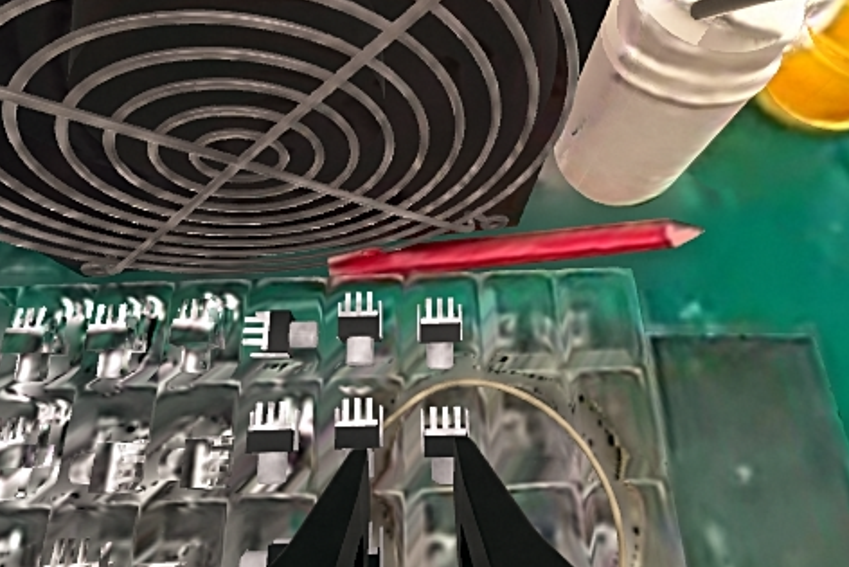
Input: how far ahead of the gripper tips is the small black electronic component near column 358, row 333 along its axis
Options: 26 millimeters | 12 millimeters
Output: 26 millimeters
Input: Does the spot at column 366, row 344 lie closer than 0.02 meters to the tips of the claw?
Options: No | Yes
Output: No
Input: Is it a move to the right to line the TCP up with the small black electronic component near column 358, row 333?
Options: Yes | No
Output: No
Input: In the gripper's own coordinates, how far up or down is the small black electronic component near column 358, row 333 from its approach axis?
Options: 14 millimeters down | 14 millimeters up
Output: 14 millimeters up
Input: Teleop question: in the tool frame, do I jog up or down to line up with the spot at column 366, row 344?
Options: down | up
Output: up
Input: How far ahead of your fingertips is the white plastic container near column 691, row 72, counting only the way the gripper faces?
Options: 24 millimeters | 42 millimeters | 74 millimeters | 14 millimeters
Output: 24 millimeters
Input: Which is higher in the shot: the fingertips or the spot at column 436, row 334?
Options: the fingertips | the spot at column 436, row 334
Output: the spot at column 436, row 334
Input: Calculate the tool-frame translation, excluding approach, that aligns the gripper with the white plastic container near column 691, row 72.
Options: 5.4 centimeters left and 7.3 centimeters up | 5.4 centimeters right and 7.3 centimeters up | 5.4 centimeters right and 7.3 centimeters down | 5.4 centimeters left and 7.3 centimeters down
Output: 5.4 centimeters right and 7.3 centimeters up
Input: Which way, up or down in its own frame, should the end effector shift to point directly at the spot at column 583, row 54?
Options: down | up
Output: up
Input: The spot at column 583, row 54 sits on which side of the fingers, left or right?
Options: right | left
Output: right
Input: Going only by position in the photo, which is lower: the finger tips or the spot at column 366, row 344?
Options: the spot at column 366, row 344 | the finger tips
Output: the finger tips
